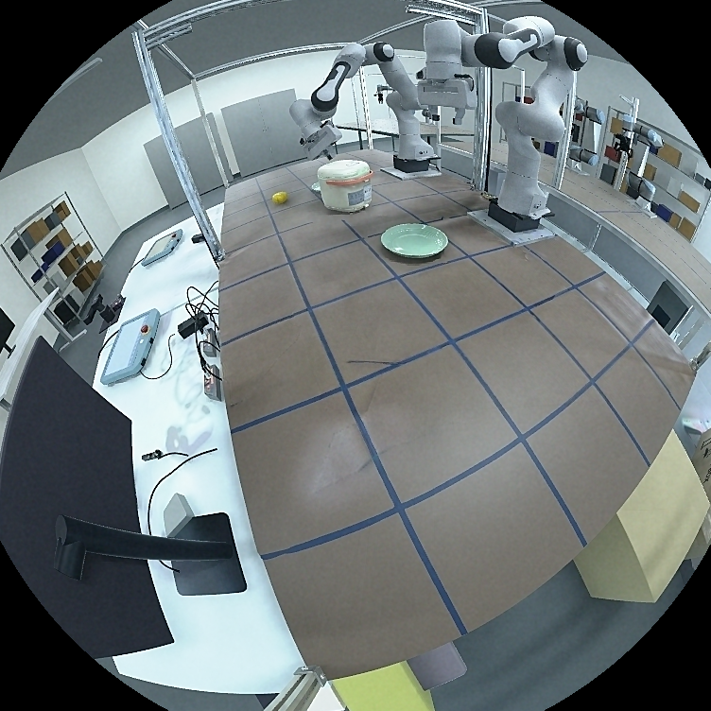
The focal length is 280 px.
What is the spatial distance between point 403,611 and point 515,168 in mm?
1113

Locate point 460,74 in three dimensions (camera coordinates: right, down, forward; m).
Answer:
(0.233, -0.625, 0.351)

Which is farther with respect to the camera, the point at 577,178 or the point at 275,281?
the point at 577,178

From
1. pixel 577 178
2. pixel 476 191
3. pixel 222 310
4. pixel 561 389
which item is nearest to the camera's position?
pixel 561 389

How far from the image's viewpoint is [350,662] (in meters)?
0.221

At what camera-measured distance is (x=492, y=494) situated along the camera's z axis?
35.9 cm

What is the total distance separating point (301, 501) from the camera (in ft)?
1.289

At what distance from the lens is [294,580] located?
31.4 cm

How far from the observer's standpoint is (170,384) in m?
0.676

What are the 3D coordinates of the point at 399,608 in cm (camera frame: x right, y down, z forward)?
(6.2, 36.1, 27.4)

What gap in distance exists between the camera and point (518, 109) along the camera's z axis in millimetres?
481

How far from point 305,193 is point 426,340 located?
108.8 cm

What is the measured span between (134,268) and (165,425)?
4.300 feet

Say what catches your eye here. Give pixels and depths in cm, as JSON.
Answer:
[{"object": "teach pendant", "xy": [123, 350], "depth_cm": 75.6}, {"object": "green plate", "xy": [416, 241], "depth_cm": 77.6}, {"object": "white rice cooker", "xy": [346, 182], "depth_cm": 84.3}]

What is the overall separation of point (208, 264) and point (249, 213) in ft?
1.087

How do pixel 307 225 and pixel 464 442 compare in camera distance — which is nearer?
pixel 464 442

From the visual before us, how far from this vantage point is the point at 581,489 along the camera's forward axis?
1.060ft

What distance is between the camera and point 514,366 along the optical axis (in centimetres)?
49.1
